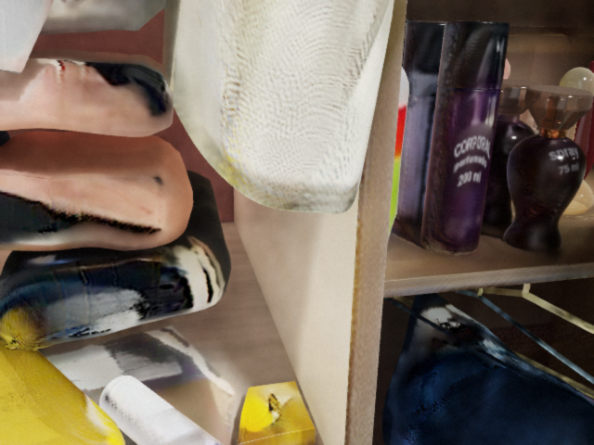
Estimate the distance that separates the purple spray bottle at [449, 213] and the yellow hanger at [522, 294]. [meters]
Approx. 0.209 metres

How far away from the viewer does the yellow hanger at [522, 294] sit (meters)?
Approx. 0.616 metres

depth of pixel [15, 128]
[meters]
Approx. 0.362 metres

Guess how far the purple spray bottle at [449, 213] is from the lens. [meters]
Approx. 0.466 metres

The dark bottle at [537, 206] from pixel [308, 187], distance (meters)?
Approx. 0.322 metres

